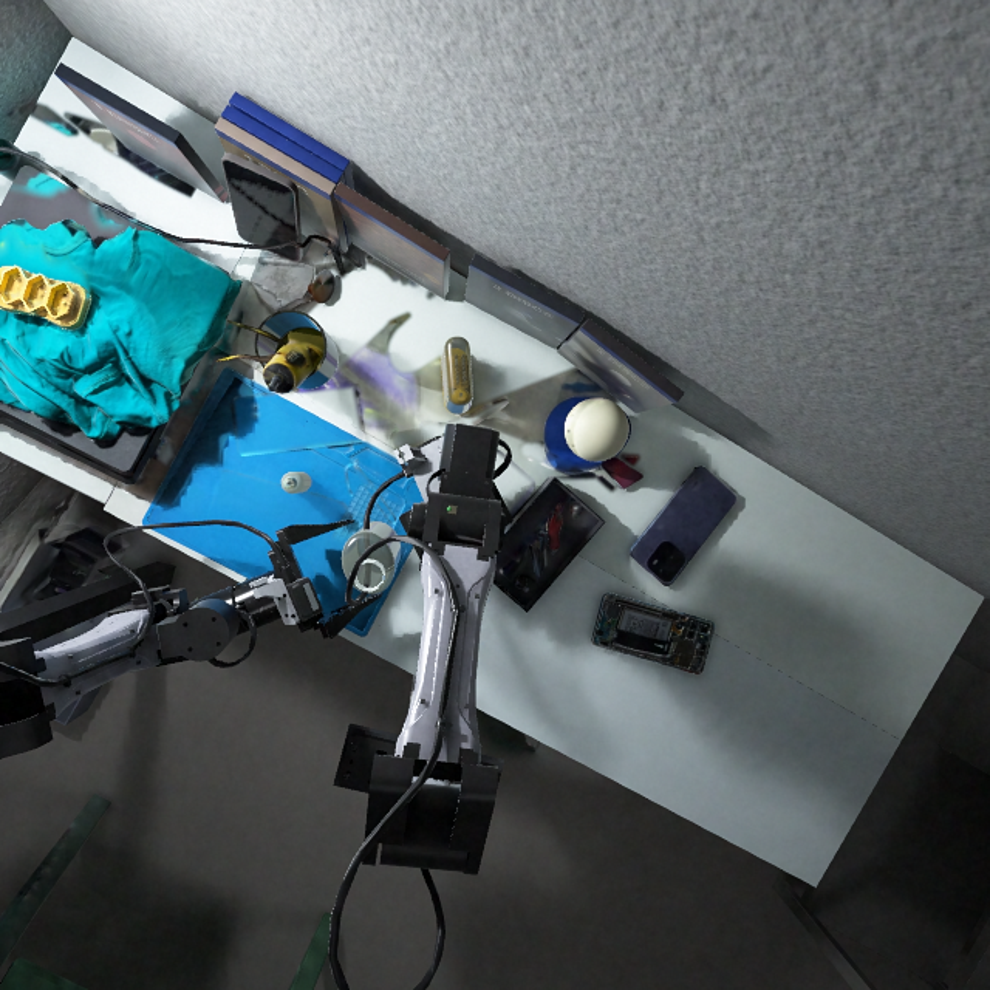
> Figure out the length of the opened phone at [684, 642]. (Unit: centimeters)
16.1cm
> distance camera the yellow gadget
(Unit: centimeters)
76.3cm
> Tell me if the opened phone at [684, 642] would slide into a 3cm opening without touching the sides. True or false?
False
